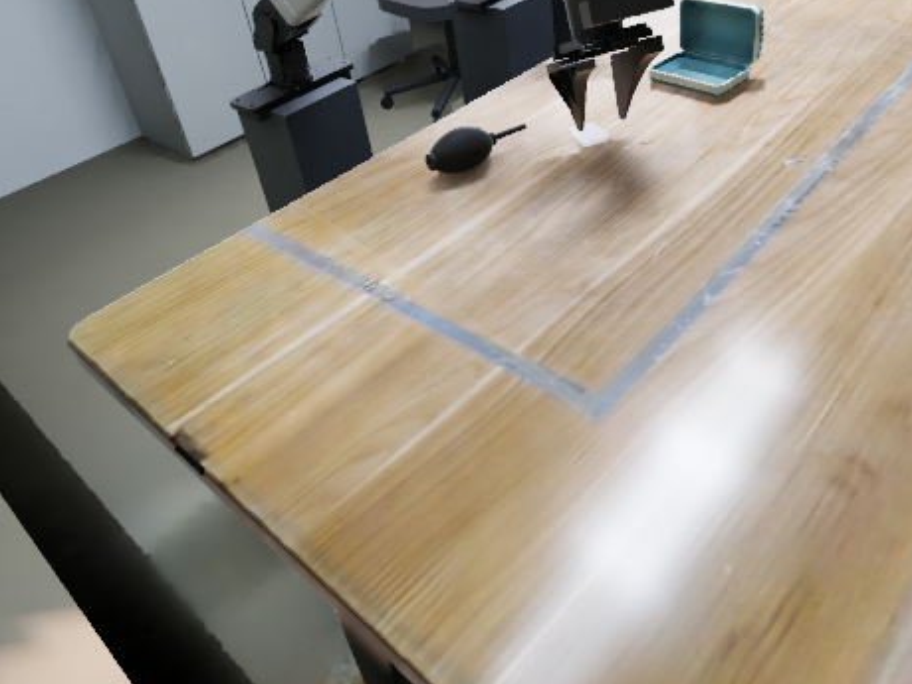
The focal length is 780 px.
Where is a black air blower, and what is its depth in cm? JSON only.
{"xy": [466, 155], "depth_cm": 89.6}
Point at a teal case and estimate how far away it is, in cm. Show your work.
Position in the image: (728, 48)
Opposite edges: (696, 93), (719, 0)
Size in pixels = sqrt((719 - 696)**2 + (93 - 0)**2) = 96 px
Physical size ~ 12.6 cm
Depth = focal length * physical size / size in pixels = 780 * 12.6 / 96 = 102.4 cm
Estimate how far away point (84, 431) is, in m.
1.911
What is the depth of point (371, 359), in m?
0.673
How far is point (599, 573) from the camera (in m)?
0.481
